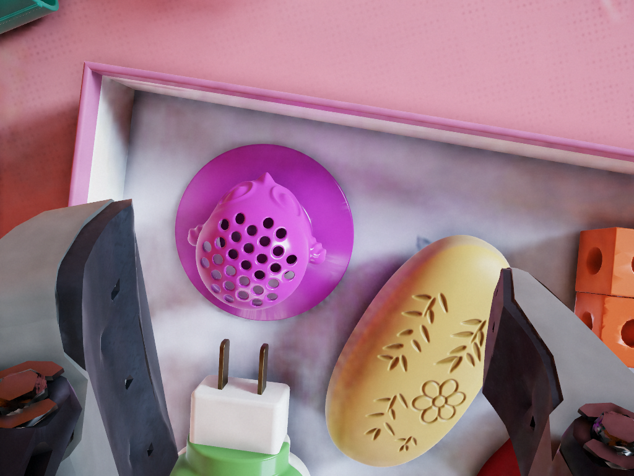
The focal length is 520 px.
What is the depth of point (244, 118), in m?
0.164
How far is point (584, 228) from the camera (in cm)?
17.0
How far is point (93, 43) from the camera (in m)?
0.163
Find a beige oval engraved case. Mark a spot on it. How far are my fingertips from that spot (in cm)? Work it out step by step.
Where the fingertips would meet: at (325, 277), depth ≈ 11.0 cm
Beige oval engraved case: at (441, 357), depth ≈ 15.0 cm
Ahead = object depth - fingertip depth = 15.0 - 11.0 = 4.0 cm
Right of the fingertips ≈ 3.4 cm
Down from the fingertips ≈ 2.6 cm
Distance = sqrt(ahead^2 + right^2 + down^2) = sqrt(4.0^2 + 3.4^2 + 2.6^2) = 5.9 cm
